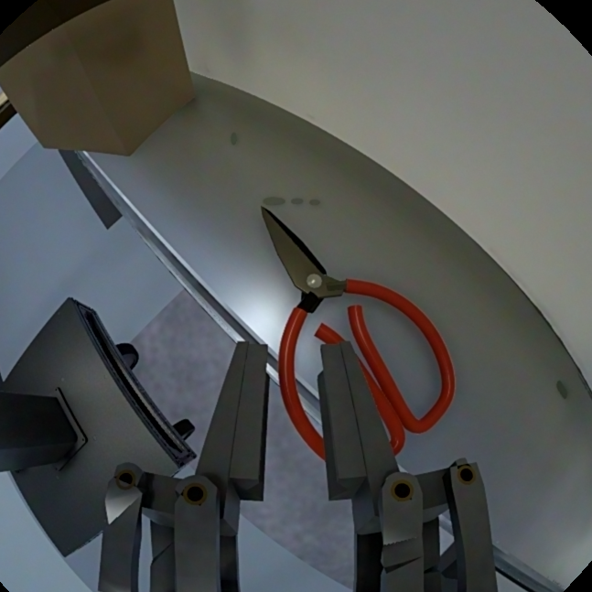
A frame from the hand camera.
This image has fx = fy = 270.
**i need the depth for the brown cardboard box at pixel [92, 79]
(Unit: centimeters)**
About 10.9 cm.

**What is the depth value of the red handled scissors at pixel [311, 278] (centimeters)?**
About 14.2 cm.

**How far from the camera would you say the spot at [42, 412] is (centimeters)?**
About 39.4 cm.

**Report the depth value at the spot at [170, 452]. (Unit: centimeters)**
About 49.9 cm.

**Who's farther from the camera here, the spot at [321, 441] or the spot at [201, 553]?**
The spot at [321, 441].

